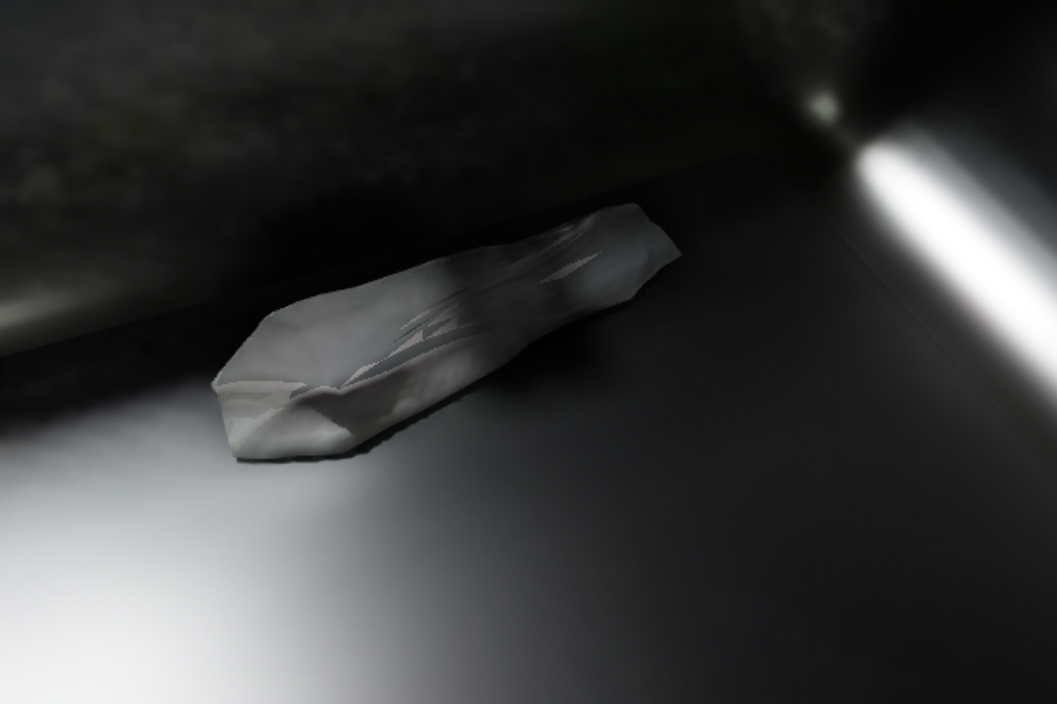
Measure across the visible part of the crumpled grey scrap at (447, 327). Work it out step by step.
Real size ≈ 2.1 cm
Opposite edges: (426, 262), (467, 385)
Apparent size = sqrt((467 - 426)^2 + (385 - 262)^2) = 130 px
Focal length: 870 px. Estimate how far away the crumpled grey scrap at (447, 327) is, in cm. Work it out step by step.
Depth = focal length * real size / apparent size = 870 * 2.1 / 130 = 14.1 cm
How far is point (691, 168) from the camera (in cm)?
18.5
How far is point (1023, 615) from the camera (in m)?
0.137
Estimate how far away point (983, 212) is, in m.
0.173
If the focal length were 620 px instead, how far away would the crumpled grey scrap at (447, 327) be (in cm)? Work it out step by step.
Depth = focal length * real size / apparent size = 620 * 2.1 / 130 = 10.0 cm
